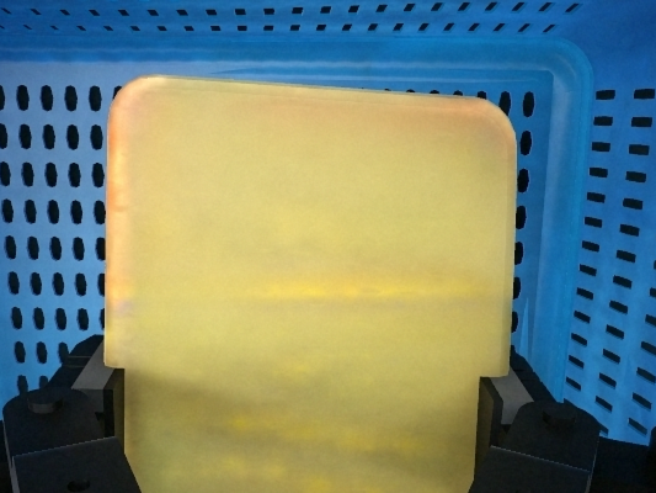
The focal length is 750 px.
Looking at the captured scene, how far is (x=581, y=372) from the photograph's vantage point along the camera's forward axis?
9.40 inches

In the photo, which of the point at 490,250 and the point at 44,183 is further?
the point at 44,183

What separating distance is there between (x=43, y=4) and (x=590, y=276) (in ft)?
0.57

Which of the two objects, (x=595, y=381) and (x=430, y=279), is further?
(x=595, y=381)

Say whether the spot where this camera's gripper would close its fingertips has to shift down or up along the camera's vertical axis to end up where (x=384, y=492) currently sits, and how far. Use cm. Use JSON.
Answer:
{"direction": "down", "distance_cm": 1.8}

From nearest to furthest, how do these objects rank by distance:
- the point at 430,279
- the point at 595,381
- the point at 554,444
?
the point at 554,444, the point at 430,279, the point at 595,381

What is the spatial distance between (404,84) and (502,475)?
0.16m

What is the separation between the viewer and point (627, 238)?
21.7 cm

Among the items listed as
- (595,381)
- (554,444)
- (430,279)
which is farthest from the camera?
(595,381)

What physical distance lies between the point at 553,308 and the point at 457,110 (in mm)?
144

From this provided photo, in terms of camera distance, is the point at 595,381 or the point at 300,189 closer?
the point at 300,189

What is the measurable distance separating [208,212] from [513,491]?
64mm

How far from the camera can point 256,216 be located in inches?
4.84

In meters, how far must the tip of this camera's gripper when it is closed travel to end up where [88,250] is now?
0.11

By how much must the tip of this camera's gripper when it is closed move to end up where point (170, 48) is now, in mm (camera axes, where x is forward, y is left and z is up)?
(71, 42, 84)

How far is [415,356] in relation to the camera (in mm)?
127

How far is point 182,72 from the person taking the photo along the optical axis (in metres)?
0.23

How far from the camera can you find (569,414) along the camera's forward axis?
111 mm

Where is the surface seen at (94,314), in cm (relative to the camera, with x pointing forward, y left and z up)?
(24.4, 7.6, -2.2)

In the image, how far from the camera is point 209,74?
0.753 feet

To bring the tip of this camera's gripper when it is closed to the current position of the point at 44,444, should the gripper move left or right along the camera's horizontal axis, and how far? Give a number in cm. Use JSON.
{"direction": "left", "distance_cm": 3.2}

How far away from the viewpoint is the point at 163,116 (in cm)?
12.0

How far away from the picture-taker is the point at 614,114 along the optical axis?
8.65 inches

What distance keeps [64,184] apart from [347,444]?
0.480 ft

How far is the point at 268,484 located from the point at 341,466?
1.3 cm

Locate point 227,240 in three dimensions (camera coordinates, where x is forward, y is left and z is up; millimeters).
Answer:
(123, 17, 1)

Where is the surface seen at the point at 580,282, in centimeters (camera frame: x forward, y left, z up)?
(23.8, -8.0, -1.2)
